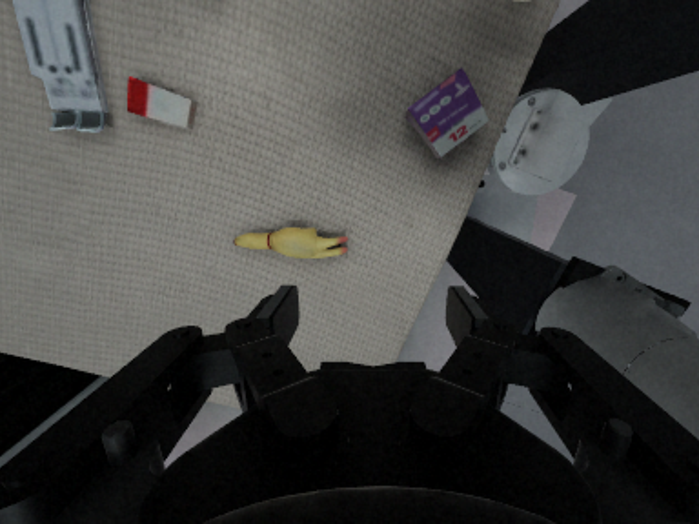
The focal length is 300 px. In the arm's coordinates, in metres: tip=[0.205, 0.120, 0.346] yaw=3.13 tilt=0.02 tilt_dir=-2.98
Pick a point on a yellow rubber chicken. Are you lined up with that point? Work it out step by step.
Yellow rubber chicken: at (290, 244)
Where the gripper would land: (368, 219)
Offset right in the picture ≈ -0.099 m
Offset up in the picture ≈ -0.027 m
Picture right, in the arm's axes = (cos(yaw), sin(yaw)) = (cos(3.13), sin(3.13)) = (-1.000, 0.012)
Picture up, in the arm's axes = (-sin(yaw), cos(yaw)) = (-0.012, -1.000)
Move = offset right × picture right + offset up × picture up = -0.099 × (-1.000, 0.012) + (-0.027) × (-0.012, -1.000) = (0.099, 0.026) m
Goal = tip + move = (0.205, 0.120) + (0.099, 0.026) = (0.304, 0.146) m
Length of the move = √(0.099² + 0.026²) = 0.102 m
Lined up (within 0.02 m)? 0.102 ≥ 0.02, so no
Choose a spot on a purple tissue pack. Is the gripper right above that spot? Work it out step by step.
Purple tissue pack: at (445, 122)
Where the gripper would land: (368, 219)
Offset right in the picture ≈ 0.086 m
Offset up in the picture ≈ 0.118 m
Picture right, in the arm's axes = (cos(yaw), sin(yaw)) = (cos(3.13), sin(3.13)) = (-1.000, 0.012)
Picture up, in the arm's axes = (-sin(yaw), cos(yaw)) = (-0.012, -1.000)
Move = offset right × picture right + offset up × picture up = 0.086 × (-1.000, 0.012) + 0.118 × (-0.012, -1.000) = (-0.087, -0.117) m
Goal = tip + move = (0.205, 0.120) + (-0.087, -0.117) = (0.118, 0.003) m
Length of the move = √((-0.087)² + (-0.117)²) = 0.146 m
Lined up (within 0.02 m)? 0.146 ≥ 0.02, so no
